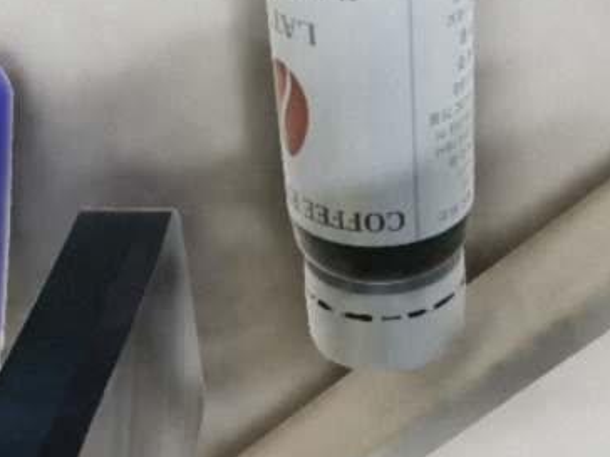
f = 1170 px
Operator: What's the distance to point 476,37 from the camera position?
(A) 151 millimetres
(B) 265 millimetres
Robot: A
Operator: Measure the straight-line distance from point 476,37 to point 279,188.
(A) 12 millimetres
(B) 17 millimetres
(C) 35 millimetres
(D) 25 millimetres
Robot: C
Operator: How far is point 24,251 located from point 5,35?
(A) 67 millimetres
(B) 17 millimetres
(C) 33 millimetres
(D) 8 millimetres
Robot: C
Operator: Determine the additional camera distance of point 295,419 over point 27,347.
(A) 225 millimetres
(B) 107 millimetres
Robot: B
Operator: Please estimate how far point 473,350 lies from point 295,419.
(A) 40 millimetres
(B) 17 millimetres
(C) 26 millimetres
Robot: A
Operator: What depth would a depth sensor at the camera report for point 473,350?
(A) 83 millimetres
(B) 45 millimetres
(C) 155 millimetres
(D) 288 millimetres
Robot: C
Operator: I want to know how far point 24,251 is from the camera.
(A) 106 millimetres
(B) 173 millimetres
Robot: B
